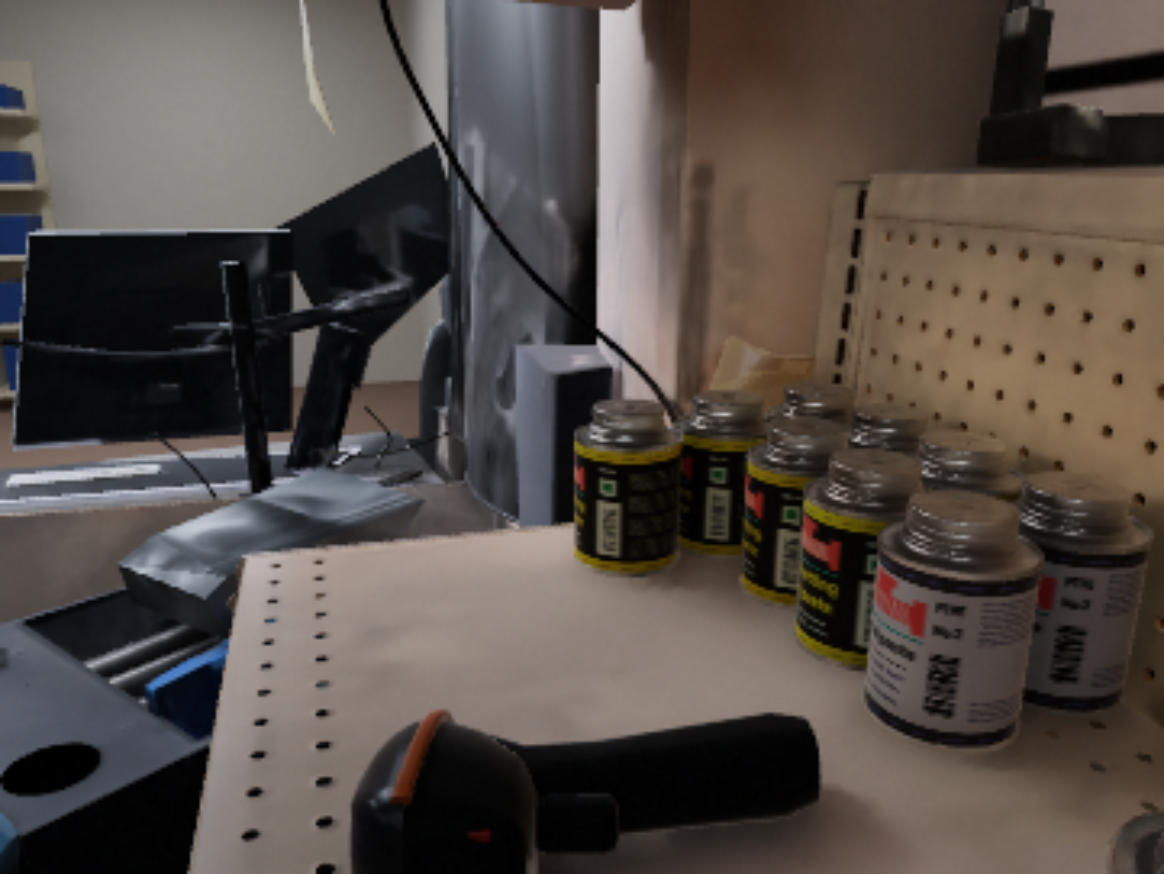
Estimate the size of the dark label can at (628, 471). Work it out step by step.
Actual size ~ 10.7 cm
Opposite edges: (628, 399), (628, 577)
Size in the image = 577 - 399 = 178 px
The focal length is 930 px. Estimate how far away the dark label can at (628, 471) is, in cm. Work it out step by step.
Depth = focal length * actual size / size in the image = 930 * 10.7 / 178 = 55.9 cm
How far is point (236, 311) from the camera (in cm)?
159.2
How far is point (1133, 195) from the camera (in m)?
0.427
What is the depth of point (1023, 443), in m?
0.503
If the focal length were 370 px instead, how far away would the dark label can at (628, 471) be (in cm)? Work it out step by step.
Depth = focal length * actual size / size in the image = 370 * 10.7 / 178 = 22.2 cm
